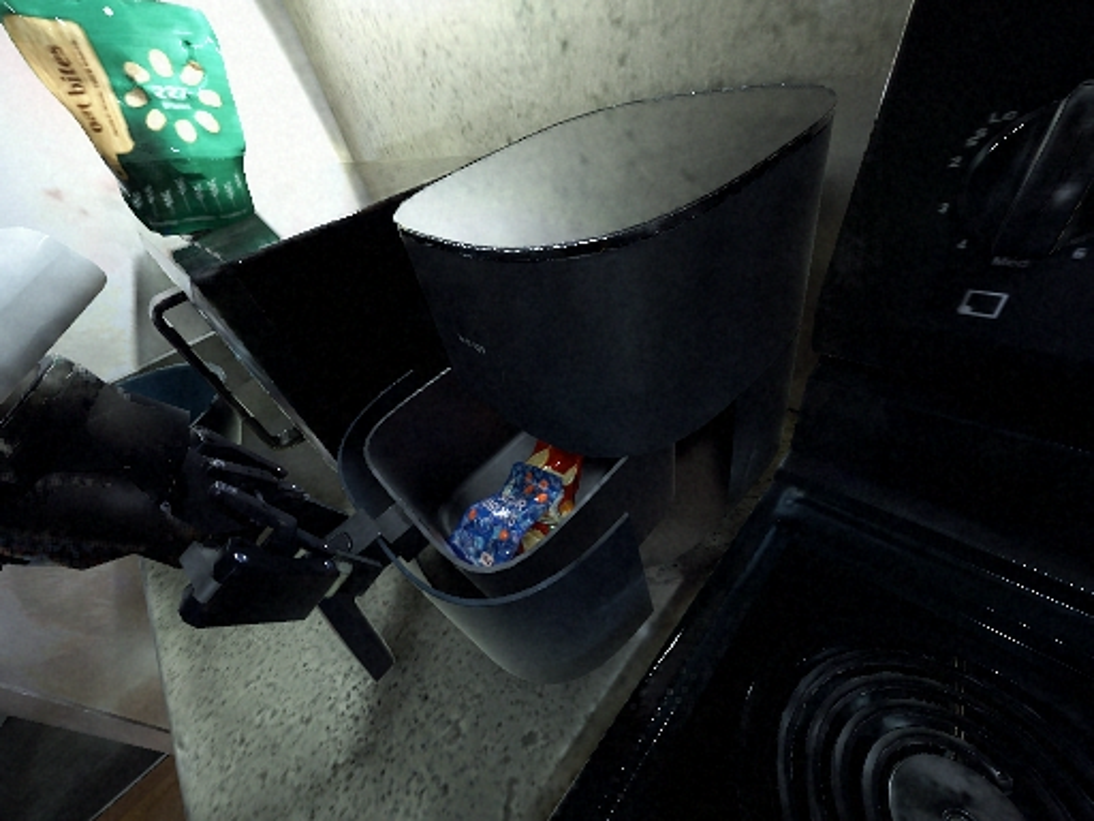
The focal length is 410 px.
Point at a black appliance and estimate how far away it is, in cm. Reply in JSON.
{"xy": [663, 304], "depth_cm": 19.8}
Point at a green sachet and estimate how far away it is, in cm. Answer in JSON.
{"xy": [146, 80], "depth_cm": 39.4}
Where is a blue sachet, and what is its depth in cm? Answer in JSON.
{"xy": [498, 541], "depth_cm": 35.6}
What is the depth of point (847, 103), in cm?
28.5
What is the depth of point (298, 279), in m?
0.363
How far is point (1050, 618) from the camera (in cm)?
23.2
